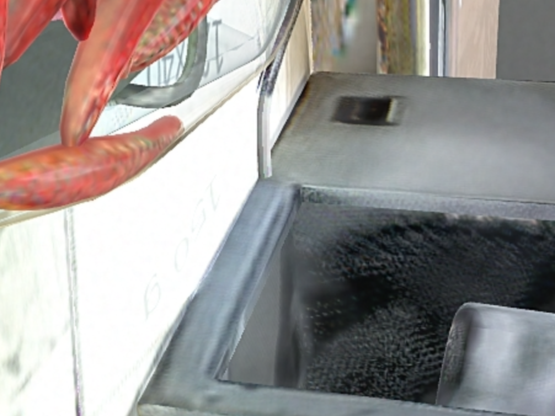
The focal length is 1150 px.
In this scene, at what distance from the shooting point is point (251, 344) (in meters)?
0.589

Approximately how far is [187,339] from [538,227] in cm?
20.0

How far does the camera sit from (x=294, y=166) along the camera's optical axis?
0.630 m

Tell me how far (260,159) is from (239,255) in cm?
6.4

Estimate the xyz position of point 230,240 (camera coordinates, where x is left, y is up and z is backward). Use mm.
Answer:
(23, -16, -579)

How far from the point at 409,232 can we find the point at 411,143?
0.051m

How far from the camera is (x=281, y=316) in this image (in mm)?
641

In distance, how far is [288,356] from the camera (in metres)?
0.666

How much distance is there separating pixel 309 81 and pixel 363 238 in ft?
0.399

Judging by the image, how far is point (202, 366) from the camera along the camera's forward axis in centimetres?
50.6

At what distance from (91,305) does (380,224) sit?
0.768 feet

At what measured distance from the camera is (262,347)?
610 mm

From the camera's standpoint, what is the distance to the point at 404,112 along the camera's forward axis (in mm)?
665

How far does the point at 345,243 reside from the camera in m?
0.642

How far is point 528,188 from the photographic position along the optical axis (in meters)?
0.589

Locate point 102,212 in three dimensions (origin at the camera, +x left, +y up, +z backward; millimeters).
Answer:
(65, -1, -432)

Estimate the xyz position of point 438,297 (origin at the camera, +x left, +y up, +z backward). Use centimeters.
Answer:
(-9.1, -5.0, -64.8)

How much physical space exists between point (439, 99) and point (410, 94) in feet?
0.062
